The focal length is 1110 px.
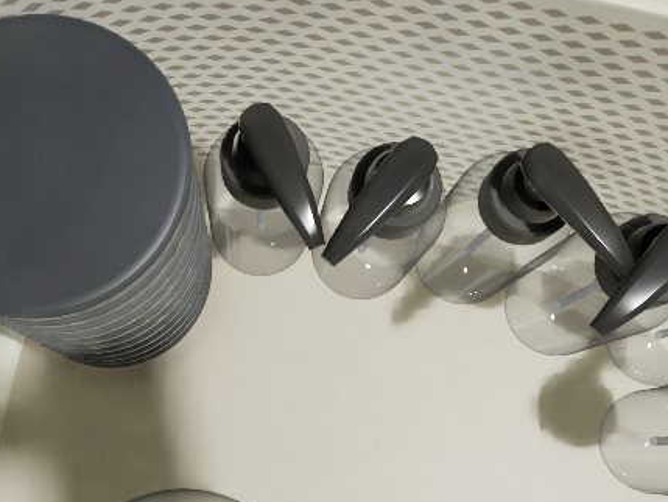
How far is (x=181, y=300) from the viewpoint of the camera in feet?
1.187

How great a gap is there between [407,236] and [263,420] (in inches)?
4.93

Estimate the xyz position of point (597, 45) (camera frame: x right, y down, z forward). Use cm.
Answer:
(7.5, -5.9, 32.3)

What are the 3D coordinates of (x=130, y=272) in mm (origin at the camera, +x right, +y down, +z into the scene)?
(-49, 5, 266)

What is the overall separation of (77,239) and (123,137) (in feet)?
0.091

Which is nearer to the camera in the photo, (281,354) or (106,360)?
(106,360)

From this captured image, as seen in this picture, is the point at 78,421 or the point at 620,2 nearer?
the point at 620,2

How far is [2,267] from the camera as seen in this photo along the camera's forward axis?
264 millimetres

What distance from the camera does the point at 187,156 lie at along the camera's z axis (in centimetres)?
27.2

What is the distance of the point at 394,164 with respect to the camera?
311mm

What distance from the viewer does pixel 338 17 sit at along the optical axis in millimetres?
332

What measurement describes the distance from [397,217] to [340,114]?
73mm

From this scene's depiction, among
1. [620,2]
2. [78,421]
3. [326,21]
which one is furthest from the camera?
[78,421]

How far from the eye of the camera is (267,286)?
1.465 feet

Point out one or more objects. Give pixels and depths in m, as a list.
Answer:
- clear pump bottle (268, 222): 0.351 m
- dark grey lid (5, 114): 0.270 m

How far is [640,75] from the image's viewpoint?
0.334 m

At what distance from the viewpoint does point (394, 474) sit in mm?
438

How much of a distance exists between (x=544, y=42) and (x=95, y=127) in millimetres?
136
